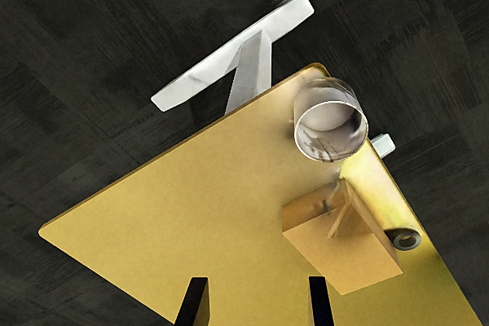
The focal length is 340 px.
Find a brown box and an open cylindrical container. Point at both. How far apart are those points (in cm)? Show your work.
Brown box: pixel (328, 209), depth ≈ 53.4 cm
Open cylindrical container: pixel (336, 103), depth ≈ 49.5 cm
Gap in the image plane ≈ 16.2 cm
Depth gap = 53.4 - 49.5 = 3.9 cm
Straight-line distance = √(gap in the image plane² + depth gap²) = √(16.2² + 3.9²) = 16.7 cm
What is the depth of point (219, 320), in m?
0.814
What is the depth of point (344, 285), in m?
0.634
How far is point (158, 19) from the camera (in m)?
1.077
